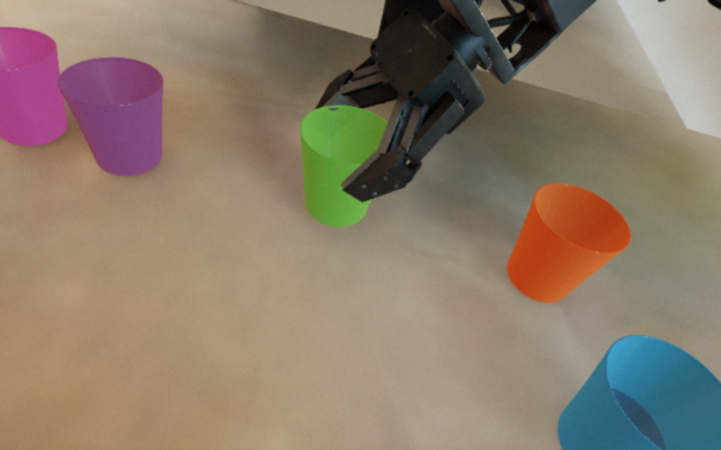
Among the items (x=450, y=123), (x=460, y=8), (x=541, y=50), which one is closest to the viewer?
(x=460, y=8)

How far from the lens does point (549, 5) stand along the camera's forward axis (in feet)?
1.05

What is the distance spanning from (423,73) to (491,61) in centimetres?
6.2

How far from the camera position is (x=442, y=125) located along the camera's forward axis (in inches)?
12.62

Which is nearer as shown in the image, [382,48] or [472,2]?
[472,2]

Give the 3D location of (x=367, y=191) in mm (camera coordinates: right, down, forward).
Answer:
(6, -25, 345)

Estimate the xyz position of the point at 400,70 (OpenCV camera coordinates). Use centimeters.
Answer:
(2.9, -11.2, 32.7)

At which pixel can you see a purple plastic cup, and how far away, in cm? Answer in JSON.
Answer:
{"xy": [92, 88], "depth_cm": 40.9}

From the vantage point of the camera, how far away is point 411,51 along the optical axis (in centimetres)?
32.7

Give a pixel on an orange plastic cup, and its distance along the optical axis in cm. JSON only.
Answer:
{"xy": [541, 255], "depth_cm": 36.5}

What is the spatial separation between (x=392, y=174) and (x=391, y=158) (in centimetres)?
1.2

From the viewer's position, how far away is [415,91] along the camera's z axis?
0.31 metres

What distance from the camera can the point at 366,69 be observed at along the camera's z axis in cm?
37.8

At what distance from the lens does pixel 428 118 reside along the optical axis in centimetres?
32.1

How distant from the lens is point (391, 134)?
1.083ft

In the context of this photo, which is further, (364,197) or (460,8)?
(364,197)

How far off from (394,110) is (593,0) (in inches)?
6.48

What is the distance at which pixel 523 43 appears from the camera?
1.172 feet
